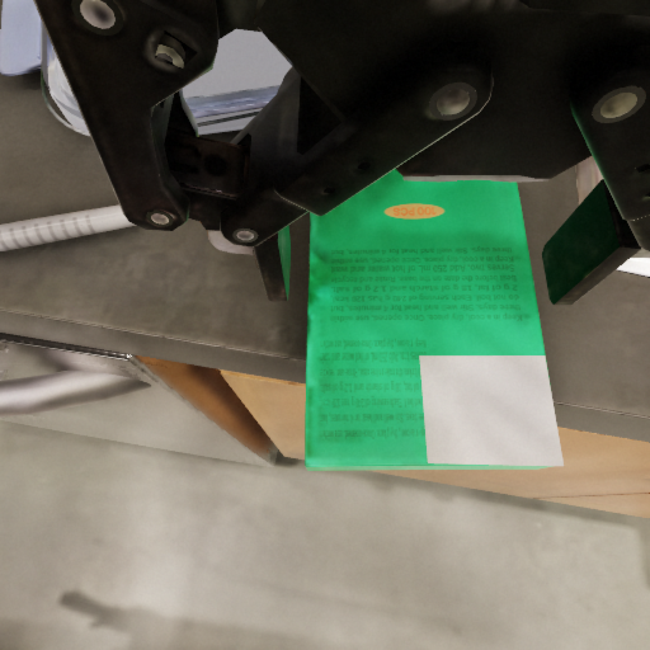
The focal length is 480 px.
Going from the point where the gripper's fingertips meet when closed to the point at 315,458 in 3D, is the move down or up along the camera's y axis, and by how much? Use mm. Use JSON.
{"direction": "down", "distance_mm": 54}

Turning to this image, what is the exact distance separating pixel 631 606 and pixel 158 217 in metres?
1.163

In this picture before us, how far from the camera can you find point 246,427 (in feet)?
1.794

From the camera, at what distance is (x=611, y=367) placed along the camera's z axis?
18.5cm

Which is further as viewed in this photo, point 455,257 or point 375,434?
point 455,257

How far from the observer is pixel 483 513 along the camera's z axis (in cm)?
97.0

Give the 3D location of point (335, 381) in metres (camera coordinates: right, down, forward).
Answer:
(0.004, 0.019, 0.160)

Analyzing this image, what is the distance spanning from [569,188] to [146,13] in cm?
20.3

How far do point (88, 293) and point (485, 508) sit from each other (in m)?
0.968

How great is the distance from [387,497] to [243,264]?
883mm

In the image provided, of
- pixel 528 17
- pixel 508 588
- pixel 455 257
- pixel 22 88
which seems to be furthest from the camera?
pixel 508 588

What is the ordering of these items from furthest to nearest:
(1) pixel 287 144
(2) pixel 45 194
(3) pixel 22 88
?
1. (3) pixel 22 88
2. (2) pixel 45 194
3. (1) pixel 287 144

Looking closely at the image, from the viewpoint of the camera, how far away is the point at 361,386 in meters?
0.160

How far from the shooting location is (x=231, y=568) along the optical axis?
93.3 centimetres

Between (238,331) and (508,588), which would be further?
(508,588)

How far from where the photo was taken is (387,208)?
7.27 inches

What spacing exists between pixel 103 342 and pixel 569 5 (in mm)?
214

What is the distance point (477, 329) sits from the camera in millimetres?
166

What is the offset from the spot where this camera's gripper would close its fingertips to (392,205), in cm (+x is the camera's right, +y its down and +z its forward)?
(-0.5, -3.5, 1.3)

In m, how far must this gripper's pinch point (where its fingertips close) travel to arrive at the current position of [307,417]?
0.057

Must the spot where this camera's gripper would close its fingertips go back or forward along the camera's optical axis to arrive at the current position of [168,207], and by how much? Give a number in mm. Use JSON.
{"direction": "back", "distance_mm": 68}

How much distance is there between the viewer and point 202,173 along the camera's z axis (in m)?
0.108

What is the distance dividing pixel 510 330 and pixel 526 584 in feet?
3.167

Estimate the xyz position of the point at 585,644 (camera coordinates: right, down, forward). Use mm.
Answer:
(486, 595, 890)

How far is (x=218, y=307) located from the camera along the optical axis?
193mm

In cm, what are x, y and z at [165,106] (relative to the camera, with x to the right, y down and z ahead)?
(-3.1, -4.2, 9.2)
